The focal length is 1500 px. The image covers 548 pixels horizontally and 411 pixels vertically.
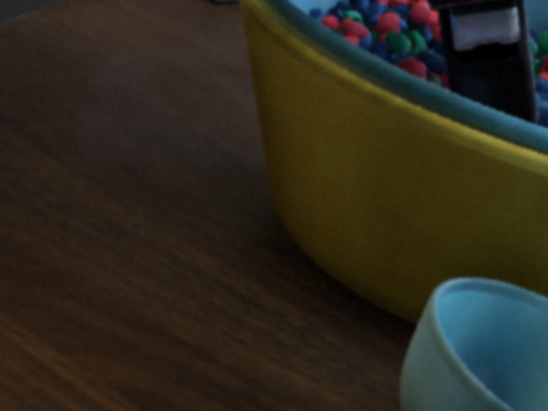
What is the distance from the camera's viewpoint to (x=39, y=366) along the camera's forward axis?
1.073ft

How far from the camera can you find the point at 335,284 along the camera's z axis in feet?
1.337

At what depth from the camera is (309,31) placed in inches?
14.24

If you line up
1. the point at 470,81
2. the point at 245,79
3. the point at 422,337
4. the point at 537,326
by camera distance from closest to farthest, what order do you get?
the point at 422,337 → the point at 537,326 → the point at 470,81 → the point at 245,79

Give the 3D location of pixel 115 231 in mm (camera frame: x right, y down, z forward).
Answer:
(-42, 7, 399)

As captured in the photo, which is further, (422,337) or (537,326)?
(537,326)

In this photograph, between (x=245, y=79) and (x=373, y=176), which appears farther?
(x=245, y=79)

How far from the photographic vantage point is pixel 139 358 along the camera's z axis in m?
0.342

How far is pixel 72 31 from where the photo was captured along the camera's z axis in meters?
0.536

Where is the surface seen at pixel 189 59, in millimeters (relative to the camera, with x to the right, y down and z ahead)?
(-31, -53, 546)

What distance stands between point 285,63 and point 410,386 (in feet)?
0.315

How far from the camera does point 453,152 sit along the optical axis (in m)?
0.345

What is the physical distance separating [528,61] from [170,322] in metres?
0.115

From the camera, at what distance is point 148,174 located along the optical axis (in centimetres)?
43.9

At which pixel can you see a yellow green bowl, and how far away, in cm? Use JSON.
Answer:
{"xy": [435, 209], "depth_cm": 35.9}

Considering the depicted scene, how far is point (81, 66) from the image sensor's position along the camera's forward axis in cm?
50.6

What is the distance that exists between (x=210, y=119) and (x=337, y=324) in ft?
0.425

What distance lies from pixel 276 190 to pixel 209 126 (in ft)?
0.271
